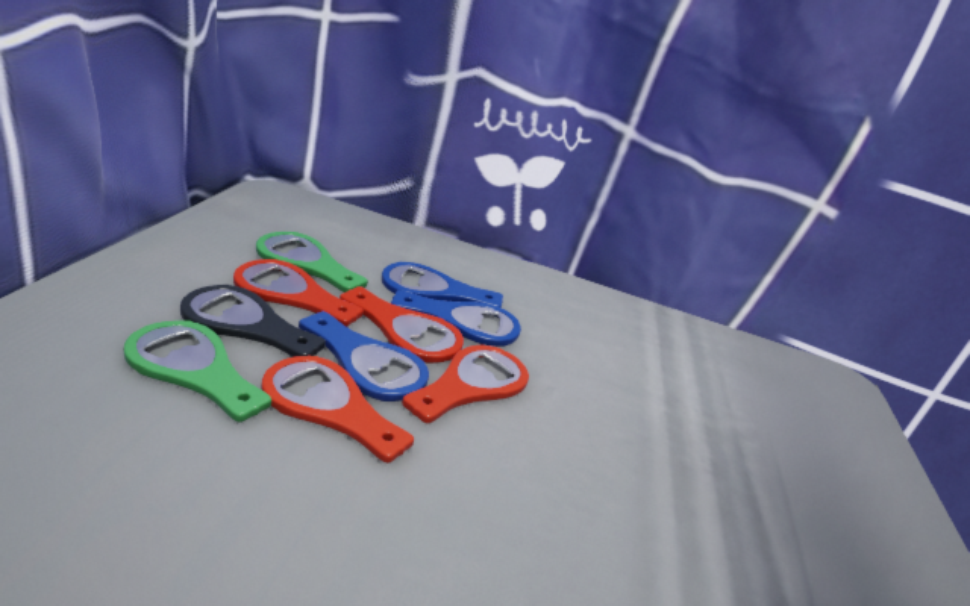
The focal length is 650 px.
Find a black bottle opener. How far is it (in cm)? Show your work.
Pixel: (258, 312)
Edge pixels: (183, 297), (325, 339)
Size in the image = sqrt((325 - 183)^2 + (339 - 297)^2) = 148 px
True size: about 9.4 cm
Depth = focal length * true size / size in the image = 650 * 9.4 / 148 = 41.3 cm
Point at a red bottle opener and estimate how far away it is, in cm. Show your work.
Pixel: (344, 402)
Edge pixels: (268, 369), (413, 438)
Size in the image = sqrt((413 - 268)^2 + (438 - 369)^2) = 161 px
True size: about 9.2 cm
Depth = focal length * true size / size in the image = 650 * 9.2 / 161 = 37.1 cm
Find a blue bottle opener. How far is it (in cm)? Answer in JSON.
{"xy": [361, 361], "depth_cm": 39.1}
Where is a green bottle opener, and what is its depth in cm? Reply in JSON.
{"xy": [197, 370], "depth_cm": 35.0}
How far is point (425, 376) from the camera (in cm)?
39.1
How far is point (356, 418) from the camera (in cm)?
34.6
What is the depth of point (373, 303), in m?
0.449
